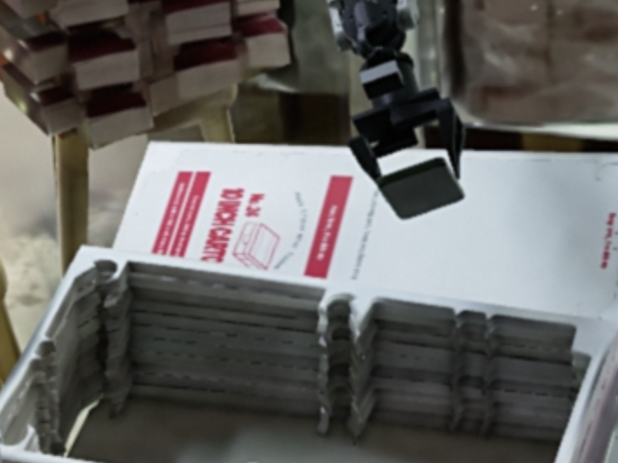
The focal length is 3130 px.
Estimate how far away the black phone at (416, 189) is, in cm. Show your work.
Actual span ≈ 8.1 cm
Edges: (385, 201), (454, 176)
Apparent span = √((454 − 385)² + (201 − 176)²) = 73 px
Depth = focal length × actual span ÷ apparent span = 3130 × 8.1 ÷ 73 = 347.3 cm
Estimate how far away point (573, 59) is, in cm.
512.9
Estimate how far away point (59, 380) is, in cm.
362.0
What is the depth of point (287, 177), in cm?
401.4
